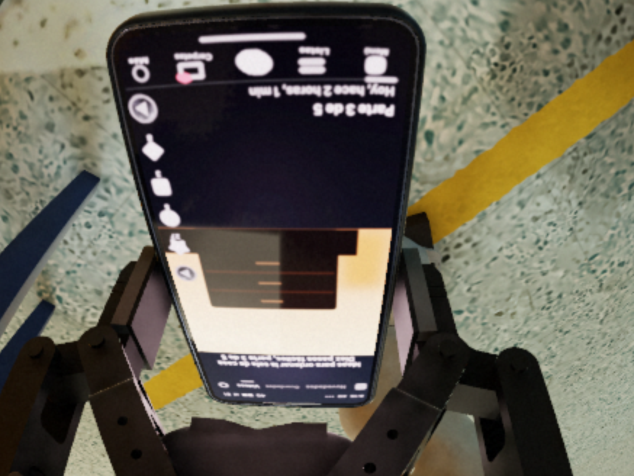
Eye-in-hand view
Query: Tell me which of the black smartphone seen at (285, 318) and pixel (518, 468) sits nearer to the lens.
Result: pixel (518, 468)
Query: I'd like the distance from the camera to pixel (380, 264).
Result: 13.3cm
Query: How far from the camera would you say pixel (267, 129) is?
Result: 10.4cm
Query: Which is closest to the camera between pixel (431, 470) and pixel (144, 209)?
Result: pixel (144, 209)
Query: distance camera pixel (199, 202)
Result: 11.9cm
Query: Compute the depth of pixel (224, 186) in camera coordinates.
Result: 11.5cm
